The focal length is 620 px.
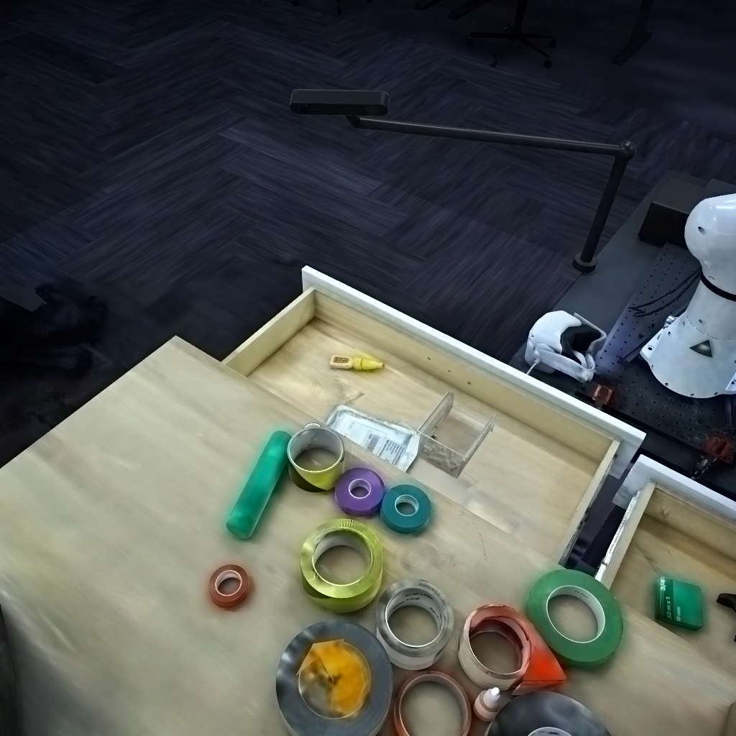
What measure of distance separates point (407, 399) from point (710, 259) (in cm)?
58.9

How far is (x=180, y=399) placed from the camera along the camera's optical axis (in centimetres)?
105.1

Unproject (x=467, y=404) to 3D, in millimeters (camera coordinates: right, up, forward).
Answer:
(202, -74, 1260)

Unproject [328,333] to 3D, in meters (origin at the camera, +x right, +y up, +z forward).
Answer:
(-0.087, 0.078, 1.383)

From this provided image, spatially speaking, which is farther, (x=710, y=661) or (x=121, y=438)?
(x=121, y=438)

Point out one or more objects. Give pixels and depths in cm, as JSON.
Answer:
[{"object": "teal tape roll", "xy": [401, 522], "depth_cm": 88.8}, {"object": "small red tape roll", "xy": [223, 600], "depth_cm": 80.6}, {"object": "grey tape roll", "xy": [350, 687], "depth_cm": 71.5}, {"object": "clear plastic box", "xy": [454, 432], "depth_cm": 120.7}, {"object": "clear tape roll", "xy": [435, 601], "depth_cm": 79.0}, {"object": "green tape roll", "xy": [610, 625], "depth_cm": 79.4}]

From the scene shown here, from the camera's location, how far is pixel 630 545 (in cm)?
106.5

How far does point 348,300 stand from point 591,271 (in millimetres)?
612

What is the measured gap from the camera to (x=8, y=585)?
0.828 m

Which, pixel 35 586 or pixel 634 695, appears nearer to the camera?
pixel 634 695

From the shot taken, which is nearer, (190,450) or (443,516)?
(443,516)

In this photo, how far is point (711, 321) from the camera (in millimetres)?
1079

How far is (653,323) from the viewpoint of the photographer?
1.347 m

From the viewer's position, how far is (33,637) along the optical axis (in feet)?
2.577

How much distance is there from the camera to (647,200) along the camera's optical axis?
5.674 ft

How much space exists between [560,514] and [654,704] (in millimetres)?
372

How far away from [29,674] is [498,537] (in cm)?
63.1

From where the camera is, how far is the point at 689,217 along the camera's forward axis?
99.2 cm
